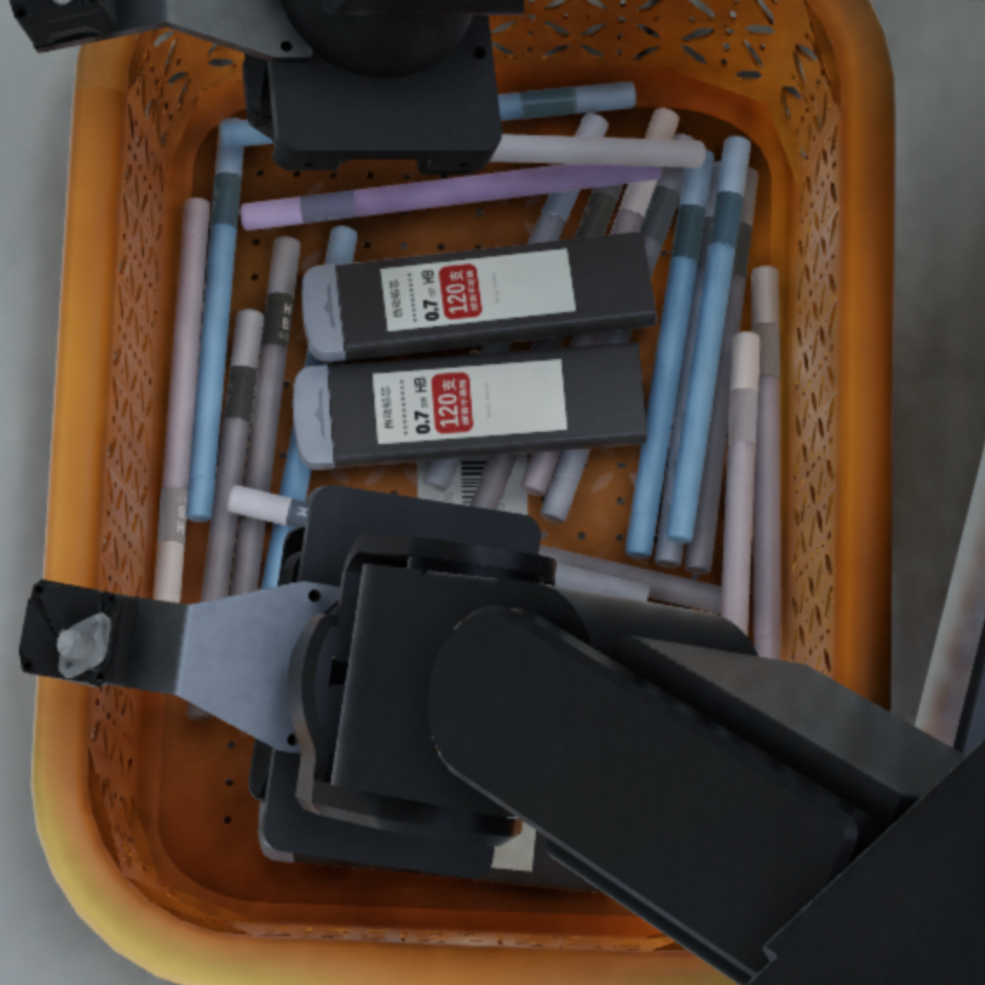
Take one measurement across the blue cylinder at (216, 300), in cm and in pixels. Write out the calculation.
True span ≈ 12.6 cm
Opposite edges: (198, 521), (230, 147)
Span in the image = √((230 - 198)² + (521 - 147)²) = 375 px
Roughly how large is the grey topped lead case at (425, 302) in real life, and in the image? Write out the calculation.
True span ≈ 11.0 cm
Opposite edges: (303, 316), (650, 277)
Span in the image = √((650 - 303)² + (316 - 277)²) = 349 px
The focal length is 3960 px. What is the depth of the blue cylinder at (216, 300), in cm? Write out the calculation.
Depth = focal length · true span / span in the image = 3960 · 12.6 / 375 = 133.1 cm
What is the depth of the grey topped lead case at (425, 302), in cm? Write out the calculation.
Depth = focal length · true span / span in the image = 3960 · 11.0 / 349 = 124.8 cm
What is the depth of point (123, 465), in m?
1.219
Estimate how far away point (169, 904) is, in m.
1.162
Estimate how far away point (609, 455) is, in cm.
126.4
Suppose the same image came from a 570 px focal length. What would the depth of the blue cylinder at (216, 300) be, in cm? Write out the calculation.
Depth = focal length · true span / span in the image = 570 · 12.6 / 375 = 19.2 cm
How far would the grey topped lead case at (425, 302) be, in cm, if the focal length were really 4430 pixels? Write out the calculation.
Depth = focal length · true span / span in the image = 4430 · 11.0 / 349 = 139.6 cm
